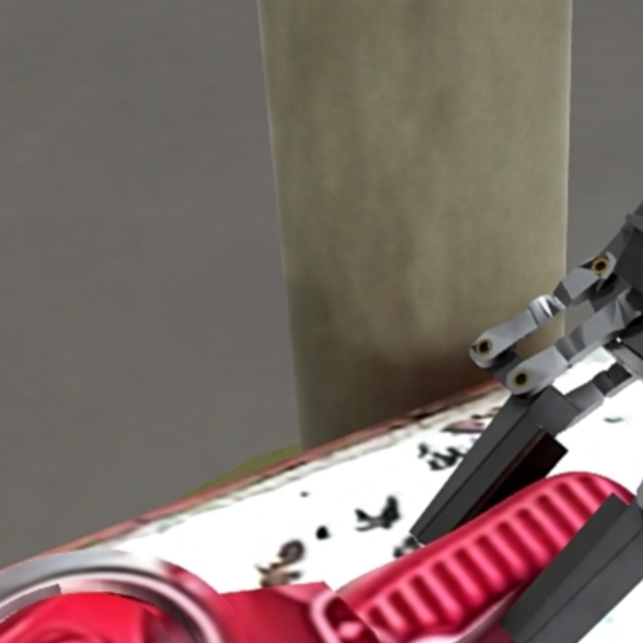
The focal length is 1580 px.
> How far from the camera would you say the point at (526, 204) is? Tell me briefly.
789 mm or so.
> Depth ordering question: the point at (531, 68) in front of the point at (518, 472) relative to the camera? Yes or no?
No.
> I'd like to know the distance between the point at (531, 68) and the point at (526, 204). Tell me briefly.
Roughly 74 mm in a straight line.
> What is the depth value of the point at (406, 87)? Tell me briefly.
That's 732 mm.
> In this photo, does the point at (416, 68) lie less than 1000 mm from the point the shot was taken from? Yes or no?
Yes.
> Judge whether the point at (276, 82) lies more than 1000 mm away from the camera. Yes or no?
No.
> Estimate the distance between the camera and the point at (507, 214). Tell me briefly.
784 mm or so.
